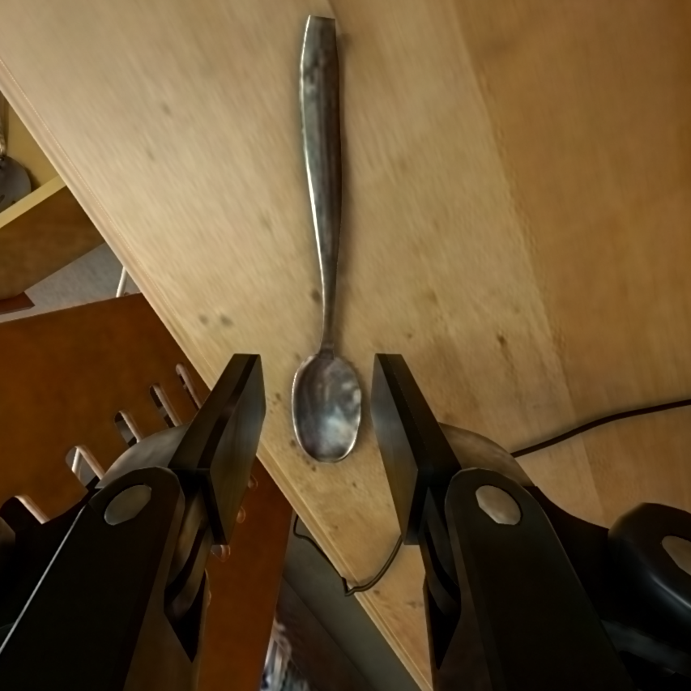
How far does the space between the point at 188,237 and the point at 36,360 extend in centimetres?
15.6

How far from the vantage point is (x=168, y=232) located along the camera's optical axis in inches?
4.81

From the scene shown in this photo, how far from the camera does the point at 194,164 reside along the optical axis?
11.3cm

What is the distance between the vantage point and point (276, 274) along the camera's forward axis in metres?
0.135

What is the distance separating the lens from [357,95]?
11.1 cm

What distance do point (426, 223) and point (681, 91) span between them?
12.1 cm

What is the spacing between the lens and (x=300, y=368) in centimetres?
15.0

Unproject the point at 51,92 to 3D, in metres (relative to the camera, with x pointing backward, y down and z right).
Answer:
(-0.097, -0.112, -0.130)

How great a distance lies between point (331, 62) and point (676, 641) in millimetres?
169

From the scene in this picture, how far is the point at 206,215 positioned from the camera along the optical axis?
4.78 inches

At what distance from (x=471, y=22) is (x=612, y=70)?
0.218 ft

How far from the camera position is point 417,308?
14.9cm

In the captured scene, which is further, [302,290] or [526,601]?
[302,290]

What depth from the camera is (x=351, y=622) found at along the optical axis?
145.0 centimetres

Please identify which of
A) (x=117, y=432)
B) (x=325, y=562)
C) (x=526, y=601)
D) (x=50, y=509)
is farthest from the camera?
(x=325, y=562)

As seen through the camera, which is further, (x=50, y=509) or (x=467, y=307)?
(x=50, y=509)

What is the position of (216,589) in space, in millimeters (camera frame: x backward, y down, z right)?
(-292, 244, -136)
